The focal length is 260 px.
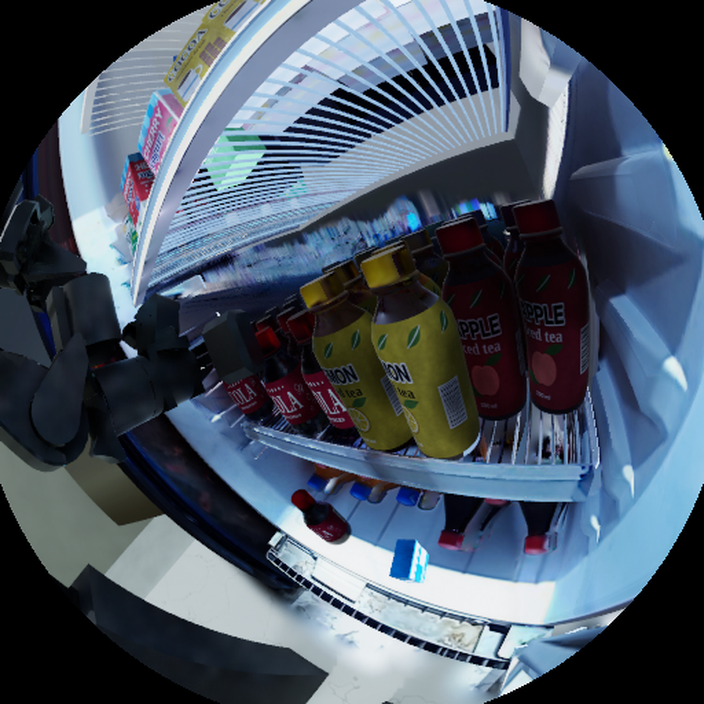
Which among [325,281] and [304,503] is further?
[304,503]

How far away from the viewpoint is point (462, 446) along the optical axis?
0.161 metres

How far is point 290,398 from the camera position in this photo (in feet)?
0.821

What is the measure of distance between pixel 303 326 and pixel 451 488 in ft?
0.587

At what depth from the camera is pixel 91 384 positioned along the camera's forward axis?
11.7cm

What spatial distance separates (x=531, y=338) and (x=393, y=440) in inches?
5.06

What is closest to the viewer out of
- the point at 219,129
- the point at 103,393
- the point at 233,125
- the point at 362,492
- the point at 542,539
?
the point at 219,129

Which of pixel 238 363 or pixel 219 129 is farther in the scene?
pixel 238 363

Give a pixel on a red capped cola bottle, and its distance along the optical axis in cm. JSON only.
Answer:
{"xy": [326, 524], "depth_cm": 30.8}

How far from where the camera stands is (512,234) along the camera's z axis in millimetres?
162

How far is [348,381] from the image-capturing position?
17.6 cm

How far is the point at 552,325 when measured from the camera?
4.87 inches

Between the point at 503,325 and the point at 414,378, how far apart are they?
69 millimetres

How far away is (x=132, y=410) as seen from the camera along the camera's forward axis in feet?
0.469

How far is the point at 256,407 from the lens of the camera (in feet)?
1.143

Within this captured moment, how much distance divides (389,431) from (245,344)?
139 millimetres

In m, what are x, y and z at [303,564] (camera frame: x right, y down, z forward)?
(-0.090, 0.392, 0.358)

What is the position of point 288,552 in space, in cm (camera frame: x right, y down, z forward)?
(-12.6, 39.4, 39.2)
